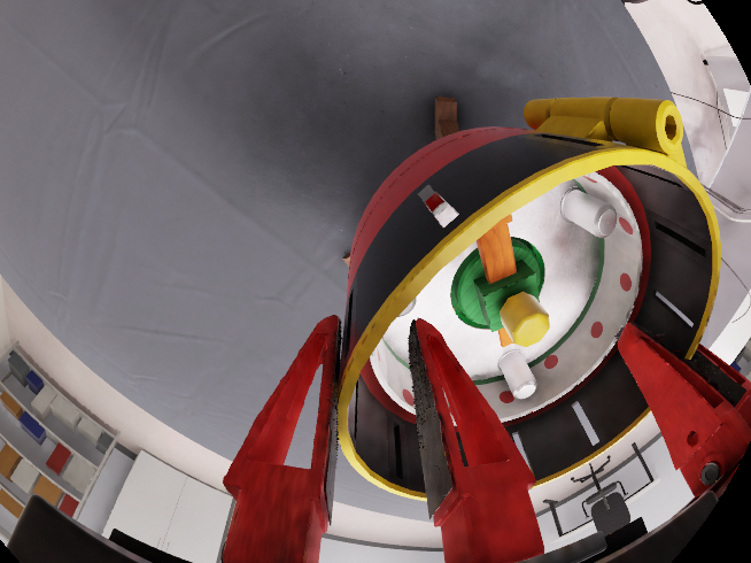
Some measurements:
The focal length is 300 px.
Question: Left or right: where is the point at (182, 309) relative to the jaws?
Answer: left

Question: Approach-axis distance from fingertips to the point at (580, 318), please. I need it in meters.
Answer: roughly 0.035 metres

Question: Distance from the jaw tips to the point at (323, 98) along the approach axis? I need it in meters.
Answer: roughly 0.170 metres

Question: Looking down the gripper's axis, how far ahead of the tips is the point at (182, 309)? I need it in meters.
Answer: roughly 0.167 metres

Question: To get my fingers lined up with the point at (323, 98), which way and how far do I move sideways? I need it in meters.
Answer: left 0.036 metres

